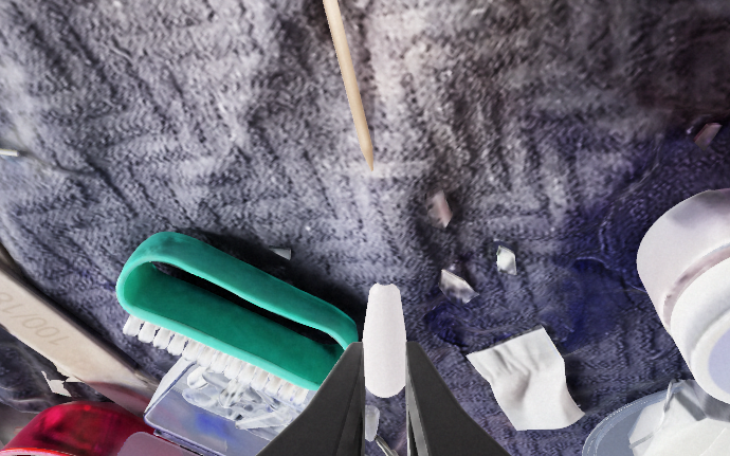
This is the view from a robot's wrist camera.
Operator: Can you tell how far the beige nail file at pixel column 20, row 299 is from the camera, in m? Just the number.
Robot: 0.204
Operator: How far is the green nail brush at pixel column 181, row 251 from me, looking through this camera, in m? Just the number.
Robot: 0.169
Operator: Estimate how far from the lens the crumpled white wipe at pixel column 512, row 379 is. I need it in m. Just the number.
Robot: 0.208
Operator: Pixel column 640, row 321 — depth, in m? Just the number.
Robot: 0.184
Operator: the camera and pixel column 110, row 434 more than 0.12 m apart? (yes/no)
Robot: Yes.
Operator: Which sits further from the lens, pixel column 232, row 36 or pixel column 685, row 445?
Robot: pixel column 685, row 445
